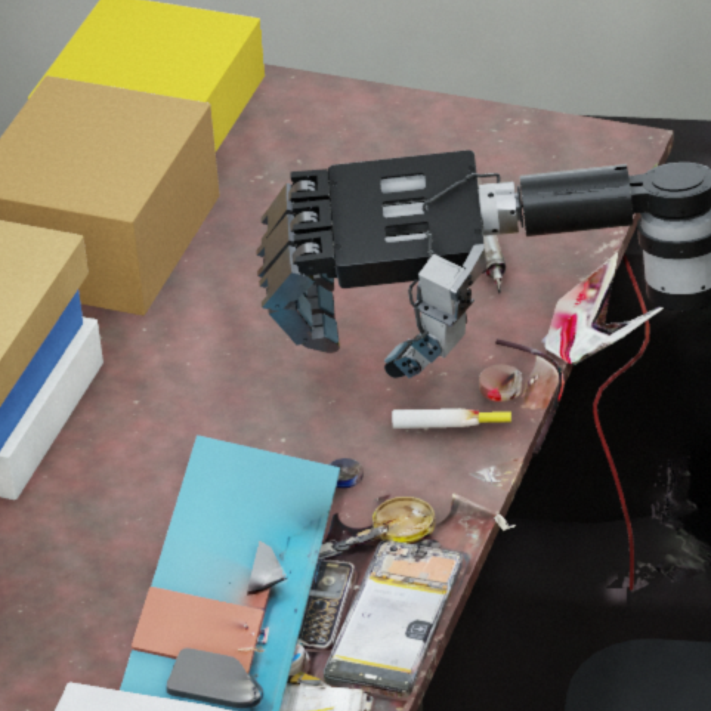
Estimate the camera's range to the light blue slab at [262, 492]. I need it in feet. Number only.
8.3
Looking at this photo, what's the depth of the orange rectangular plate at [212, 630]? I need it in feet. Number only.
7.9
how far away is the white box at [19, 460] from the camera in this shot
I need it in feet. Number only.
8.4
